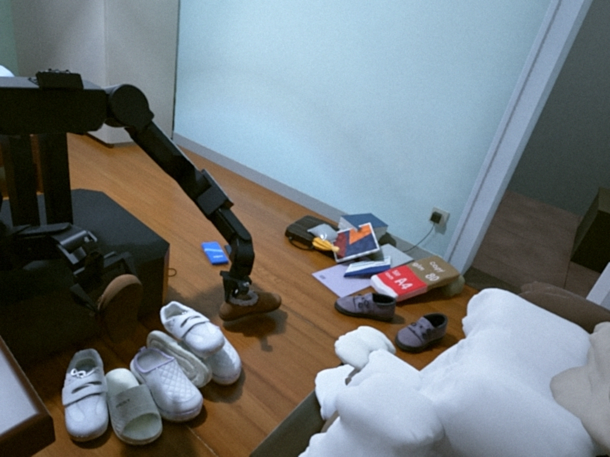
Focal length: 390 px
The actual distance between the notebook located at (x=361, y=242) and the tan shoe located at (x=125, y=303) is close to 1.297 meters.
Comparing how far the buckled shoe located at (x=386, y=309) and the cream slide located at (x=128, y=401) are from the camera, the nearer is the cream slide.
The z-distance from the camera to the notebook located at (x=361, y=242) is 1.969 meters.
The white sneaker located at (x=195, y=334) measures 0.088 meters across.
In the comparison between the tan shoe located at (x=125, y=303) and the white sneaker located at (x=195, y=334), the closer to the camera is the tan shoe.
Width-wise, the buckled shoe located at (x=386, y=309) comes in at 0.100 meters.
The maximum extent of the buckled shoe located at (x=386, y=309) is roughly 0.241 meters.
